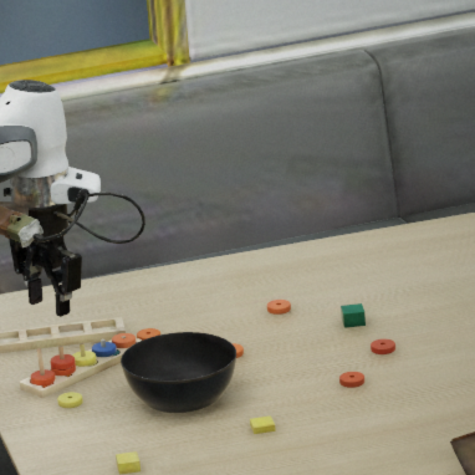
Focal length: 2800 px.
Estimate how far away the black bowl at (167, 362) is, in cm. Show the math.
True size ≈ 16.0 cm
Edges: (123, 372), (233, 372)
Size in the image = 233 - 123 = 110 px
Distance = focal length · true size / size in the image = 2800 · 16.0 / 110 = 407.3 cm
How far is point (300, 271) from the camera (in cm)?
451.3
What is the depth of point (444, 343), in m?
4.207
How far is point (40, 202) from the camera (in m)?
4.060
